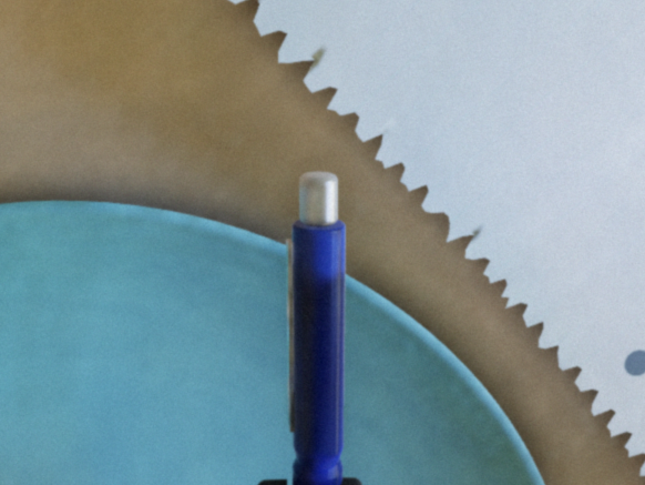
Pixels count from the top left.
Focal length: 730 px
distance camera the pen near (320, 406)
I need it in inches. ~5.4 in.
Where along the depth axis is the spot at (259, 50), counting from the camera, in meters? ~0.183 m.
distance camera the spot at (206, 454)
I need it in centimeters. ~20.8 cm.
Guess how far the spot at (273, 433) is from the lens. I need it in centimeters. ~20.6 cm.
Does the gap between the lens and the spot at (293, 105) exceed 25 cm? No.
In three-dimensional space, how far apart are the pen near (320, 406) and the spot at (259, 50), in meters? ~0.092 m.
